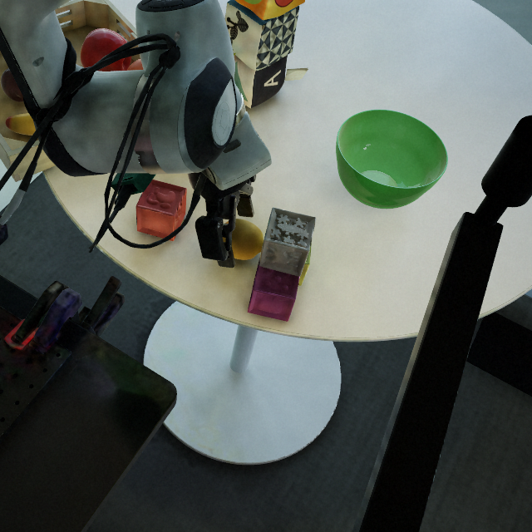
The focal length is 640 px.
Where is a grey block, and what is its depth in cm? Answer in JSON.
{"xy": [288, 257], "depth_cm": 76.9}
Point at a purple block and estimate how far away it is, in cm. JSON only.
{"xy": [277, 289], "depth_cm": 78.2}
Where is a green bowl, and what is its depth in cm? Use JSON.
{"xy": [370, 163], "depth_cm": 96.9}
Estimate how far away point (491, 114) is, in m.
1.057
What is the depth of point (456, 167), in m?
0.985
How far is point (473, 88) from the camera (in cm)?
109.2
